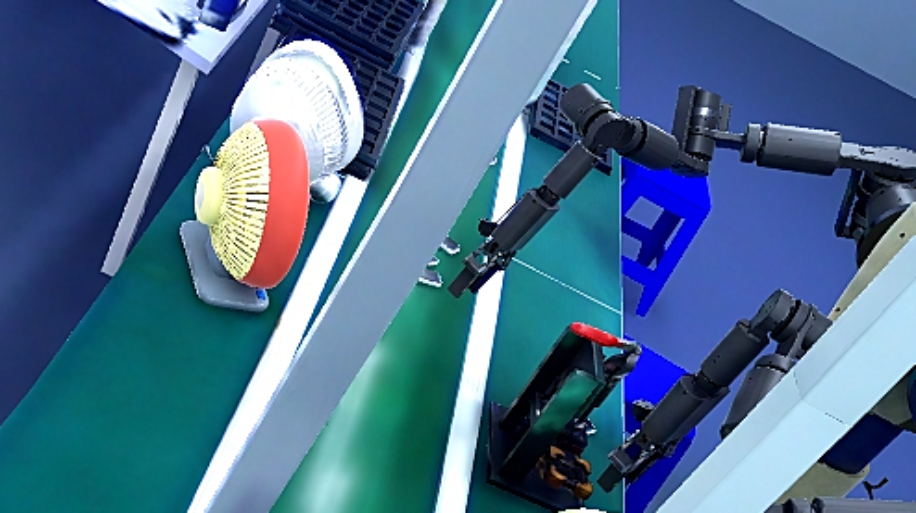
Operator: So how long's the coral desk fan at pixel (271, 221) in m? Digits only.
Robot: 0.29
